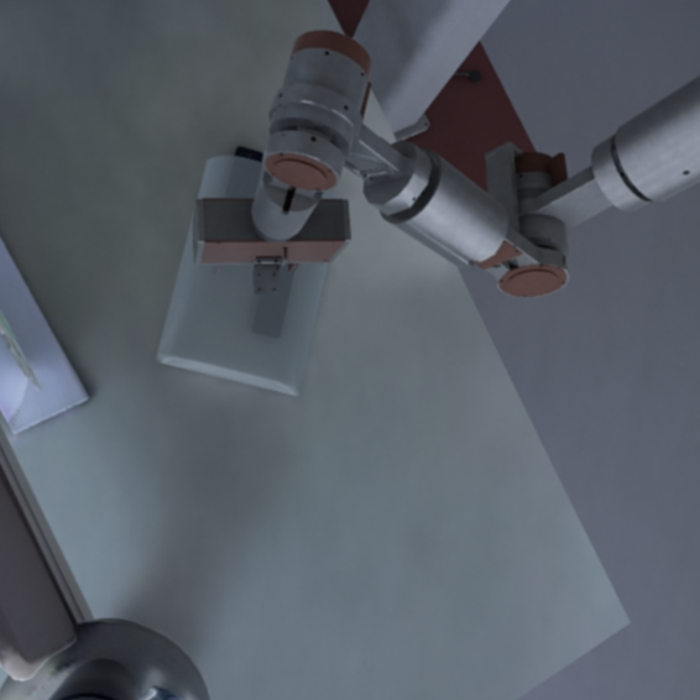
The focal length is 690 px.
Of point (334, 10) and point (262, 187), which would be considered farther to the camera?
point (334, 10)

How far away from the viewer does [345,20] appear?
1.435 meters

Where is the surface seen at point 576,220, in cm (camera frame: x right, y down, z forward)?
(23.9, -13.7, 75.9)

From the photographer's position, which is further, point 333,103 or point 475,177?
point 475,177

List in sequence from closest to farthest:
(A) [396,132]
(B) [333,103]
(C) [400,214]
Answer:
(B) [333,103] → (C) [400,214] → (A) [396,132]

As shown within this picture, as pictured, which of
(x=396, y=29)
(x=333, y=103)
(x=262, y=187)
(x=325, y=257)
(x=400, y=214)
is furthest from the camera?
(x=396, y=29)

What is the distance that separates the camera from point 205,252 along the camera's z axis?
0.694 metres

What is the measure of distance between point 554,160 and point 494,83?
81.4 cm

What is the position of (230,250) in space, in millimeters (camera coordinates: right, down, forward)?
(-120, -100, 693)

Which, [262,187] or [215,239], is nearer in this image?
[262,187]

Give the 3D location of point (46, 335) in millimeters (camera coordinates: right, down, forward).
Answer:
(-353, -17, 786)

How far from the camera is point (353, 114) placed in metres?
0.535

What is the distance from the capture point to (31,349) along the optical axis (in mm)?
780

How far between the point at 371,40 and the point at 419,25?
6.12 inches

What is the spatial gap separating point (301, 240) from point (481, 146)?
0.909 m

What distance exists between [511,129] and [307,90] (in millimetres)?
1081

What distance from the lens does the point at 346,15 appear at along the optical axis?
1.437 meters

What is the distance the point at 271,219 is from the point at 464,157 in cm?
94.4

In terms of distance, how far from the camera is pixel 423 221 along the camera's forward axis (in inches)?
24.37

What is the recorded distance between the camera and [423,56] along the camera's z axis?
1.095m

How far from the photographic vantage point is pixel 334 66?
530 millimetres

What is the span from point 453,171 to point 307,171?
0.152 meters

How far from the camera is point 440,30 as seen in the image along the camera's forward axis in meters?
1.030
